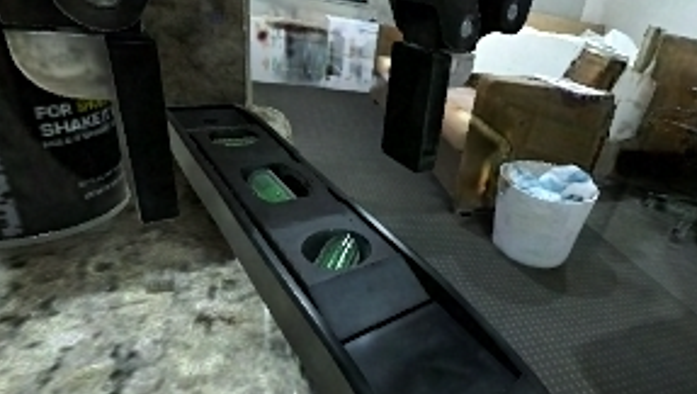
Prompt: What distance is the white round bin at (559, 224) from the camera at?
[A] 960 millimeters
[B] 1394 millimeters
[C] 2025 millimeters
Response: B

Prompt: Say the depth of the spot at pixel (423, 368).
[A] 29 millimeters
[B] 161 millimeters
[C] 51 millimeters
[D] 91 millimeters
Response: D

Prompt: is the spot at pixel (433, 239) closer than 2000 millimeters to the camera
[A] No
[B] Yes
Response: B

Prompt: Is the spot at pixel (428, 368) farther from the camera than the spot at pixel (596, 331)?
[A] No
[B] Yes
Response: A

Prompt: I'm wondering how far the white round bin at (559, 224) is from the spot at pixel (428, 368).
[A] 7407 millimeters
[B] 3375 millimeters
[C] 1538 millimeters
Response: C

Prompt: how far away is the spot at pixel (562, 297) from the camera in this shot
[A] 2719 millimeters
[B] 1384 millimeters
Response: B

Prompt: Is the spot at pixel (15, 290) at less than 65 millimeters from the camera?
[A] No
[B] Yes
Response: A

Prompt: Quick one: depth of the spot at pixel (207, 237)?
[A] 150 millimeters
[B] 233 millimeters
Response: A

